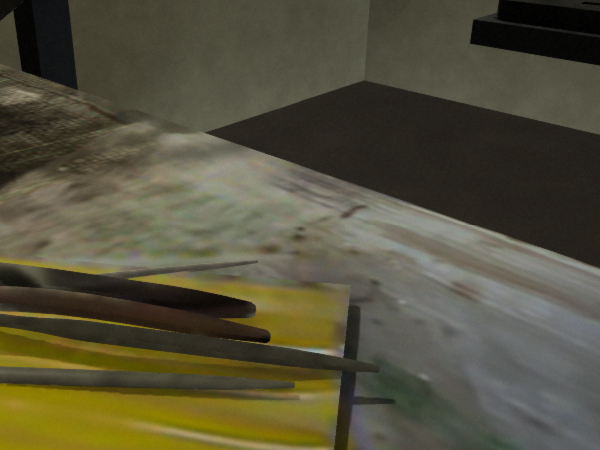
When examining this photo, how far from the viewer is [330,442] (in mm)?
127

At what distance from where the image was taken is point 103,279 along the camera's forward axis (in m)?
0.155

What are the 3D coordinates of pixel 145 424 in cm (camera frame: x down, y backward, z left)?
(3.4, -12.5, 2.6)

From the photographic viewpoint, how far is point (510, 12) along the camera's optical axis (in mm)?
395

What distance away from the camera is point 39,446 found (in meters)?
0.117

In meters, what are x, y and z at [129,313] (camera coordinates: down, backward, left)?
(0.017, -0.139, 0.032)

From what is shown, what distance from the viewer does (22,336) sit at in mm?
143

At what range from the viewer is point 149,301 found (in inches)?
6.14

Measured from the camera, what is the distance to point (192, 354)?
14.1cm

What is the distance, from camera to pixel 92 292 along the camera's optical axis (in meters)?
0.157

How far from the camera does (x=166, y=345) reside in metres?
0.140

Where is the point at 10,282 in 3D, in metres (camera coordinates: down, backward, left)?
(0.013, -0.158, 0.063)
